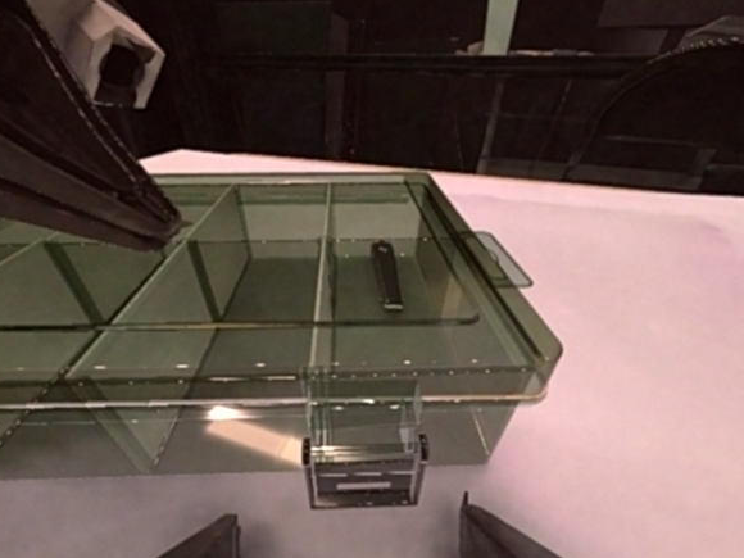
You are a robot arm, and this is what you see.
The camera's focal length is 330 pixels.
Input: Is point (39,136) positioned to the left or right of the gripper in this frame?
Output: From the hand's current position, point (39,136) is to the left.
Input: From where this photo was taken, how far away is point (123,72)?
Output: The distance from the camera to point (123,72) is 15.8 cm.
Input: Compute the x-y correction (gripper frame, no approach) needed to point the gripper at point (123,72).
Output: To line the gripper up with point (123,72) in its own frame, it should move 10.8 cm left and 15.1 cm up.
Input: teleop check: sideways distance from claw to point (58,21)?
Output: The lateral shift required before the jaws line up with point (58,21) is 11.3 cm left.
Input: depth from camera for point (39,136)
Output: From the look of it, point (39,136) is 10.1 cm from the camera.
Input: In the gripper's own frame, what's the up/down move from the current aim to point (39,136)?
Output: To line the gripper up with point (39,136) in its own frame, it must move 9.8 cm up.
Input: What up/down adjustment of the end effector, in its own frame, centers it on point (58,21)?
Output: The gripper-frame vertical offset from the gripper line to point (58,21) comes out to 15.3 cm up.
